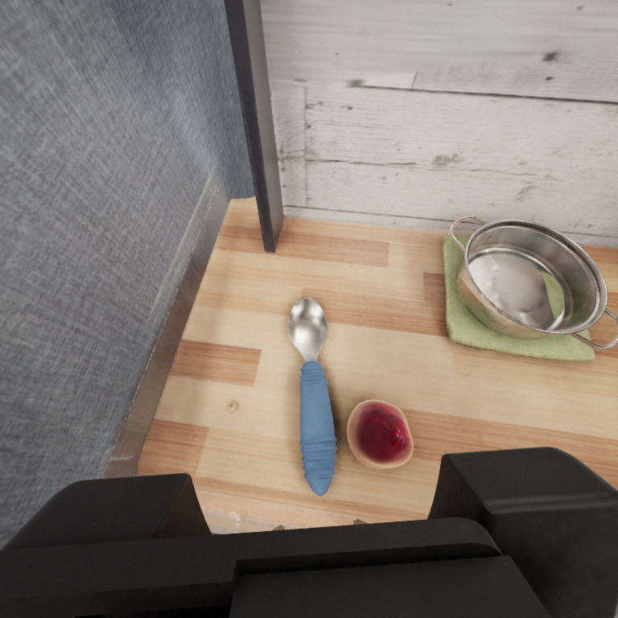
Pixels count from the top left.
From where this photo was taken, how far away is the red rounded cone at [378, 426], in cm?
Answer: The camera is 17.0 cm from the red rounded cone at [378, 426].
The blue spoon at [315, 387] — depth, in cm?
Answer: It's roughly 20.4 cm from the lens.
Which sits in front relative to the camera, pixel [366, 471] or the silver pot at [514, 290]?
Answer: Looks like pixel [366, 471].
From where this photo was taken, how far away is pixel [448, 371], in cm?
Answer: Around 22.5 cm.
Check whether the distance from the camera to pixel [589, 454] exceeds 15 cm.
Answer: yes
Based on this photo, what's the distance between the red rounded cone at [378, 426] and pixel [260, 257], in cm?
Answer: 17.8 cm
